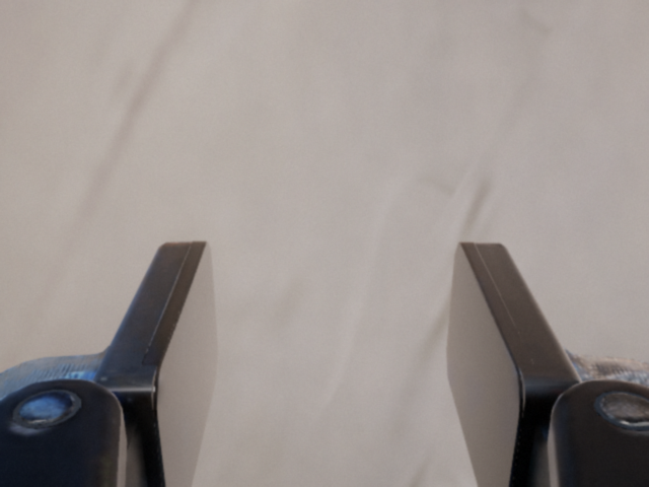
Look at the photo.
Input: Estimate how far from the lens the point at (x=541, y=455) is.
(A) 7.0 centimetres
(B) 13.4 centimetres
(C) 25.8 centimetres
Output: (A)
Input: Please determine how far apart the point at (x=617, y=396) and the point at (x=196, y=309) are.
(A) 5.0 centimetres
(B) 13.0 centimetres
(C) 3.1 centimetres
(D) 8.1 centimetres
Output: (A)
Input: From where this photo was taken, how far away is the point at (x=617, y=396)?
(A) 4.1 centimetres
(B) 10.0 centimetres
(C) 2.7 centimetres
(D) 6.4 centimetres
Output: (D)
Input: Say the depth of the point at (x=196, y=309).
(A) 9.3 centimetres
(B) 19.1 centimetres
(C) 4.5 centimetres
(D) 2.2 centimetres
Output: (A)
Input: Kindly provide the distance between the point at (x=534, y=385) and the point at (x=485, y=346).
Output: 1.5 centimetres.
Input: What distance is the point at (x=157, y=337) from the camera at?
(A) 7.8 centimetres
(B) 3.7 centimetres
Output: (A)
Input: Camera-to-point at (x=534, y=385) range?
(A) 4.6 centimetres
(B) 3.0 centimetres
(C) 7.1 centimetres
Output: (C)
